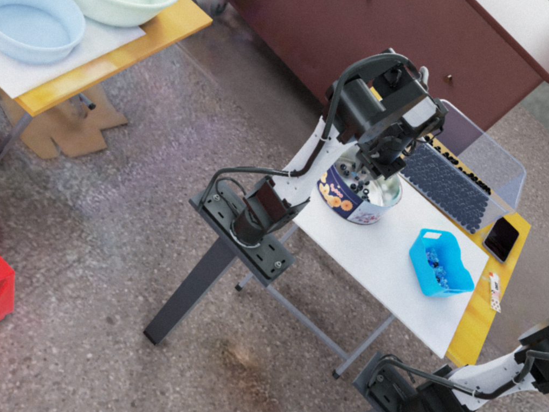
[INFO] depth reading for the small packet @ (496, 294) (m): 1.5
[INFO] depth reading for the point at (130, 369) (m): 1.5
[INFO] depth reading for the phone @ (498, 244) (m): 1.6
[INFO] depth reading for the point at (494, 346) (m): 2.1
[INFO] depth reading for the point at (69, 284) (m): 1.5
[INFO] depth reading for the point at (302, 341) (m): 1.8
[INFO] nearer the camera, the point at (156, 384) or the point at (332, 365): point at (156, 384)
